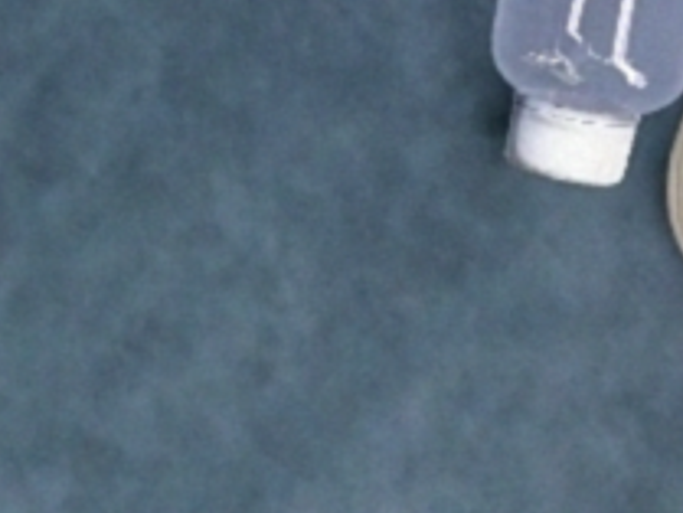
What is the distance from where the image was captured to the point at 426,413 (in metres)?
0.49

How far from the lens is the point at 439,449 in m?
0.49

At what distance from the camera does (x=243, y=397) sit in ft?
1.52

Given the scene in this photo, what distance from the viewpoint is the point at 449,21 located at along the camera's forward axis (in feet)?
1.49

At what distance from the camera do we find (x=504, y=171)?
0.47m

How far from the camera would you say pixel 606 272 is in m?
0.50

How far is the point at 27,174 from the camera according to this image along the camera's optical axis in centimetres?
41.9

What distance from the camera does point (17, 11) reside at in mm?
406

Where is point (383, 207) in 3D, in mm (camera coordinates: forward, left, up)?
(463, -12, 13)

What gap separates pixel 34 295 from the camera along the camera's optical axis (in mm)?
429
